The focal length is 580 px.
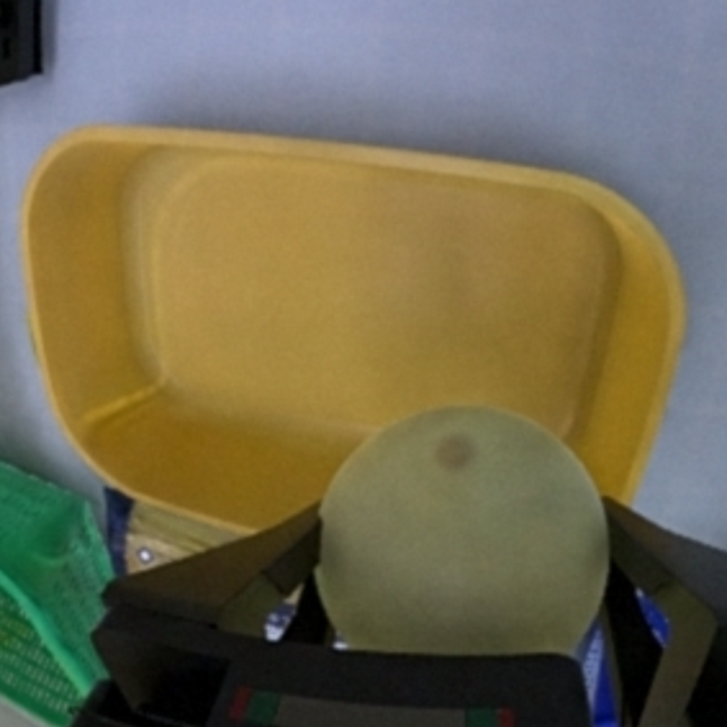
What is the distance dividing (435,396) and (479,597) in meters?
0.163

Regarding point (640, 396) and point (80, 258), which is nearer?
point (640, 396)

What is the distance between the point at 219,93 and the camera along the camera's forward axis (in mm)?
223

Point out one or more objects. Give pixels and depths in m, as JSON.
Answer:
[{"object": "pale yellow-green fruit", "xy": [437, 579], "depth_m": 0.104}]

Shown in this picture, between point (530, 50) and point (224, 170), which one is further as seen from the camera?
point (224, 170)

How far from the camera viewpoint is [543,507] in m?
0.109

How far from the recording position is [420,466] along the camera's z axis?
11.9 centimetres

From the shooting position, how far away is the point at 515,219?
21.4 cm

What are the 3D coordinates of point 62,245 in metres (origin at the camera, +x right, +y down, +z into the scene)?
(-0.128, -0.042, 0.222)

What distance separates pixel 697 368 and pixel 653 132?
4.26 inches

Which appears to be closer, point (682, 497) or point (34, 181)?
point (34, 181)

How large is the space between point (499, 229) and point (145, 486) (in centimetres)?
19.1

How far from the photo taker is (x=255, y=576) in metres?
0.095

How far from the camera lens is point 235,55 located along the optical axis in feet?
0.700

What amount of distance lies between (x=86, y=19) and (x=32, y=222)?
0.347 feet

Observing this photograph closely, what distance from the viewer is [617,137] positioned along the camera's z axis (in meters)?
0.192

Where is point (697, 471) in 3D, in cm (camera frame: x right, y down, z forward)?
(16.1, 6.1, 25.5)

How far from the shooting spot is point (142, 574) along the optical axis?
9.0 cm
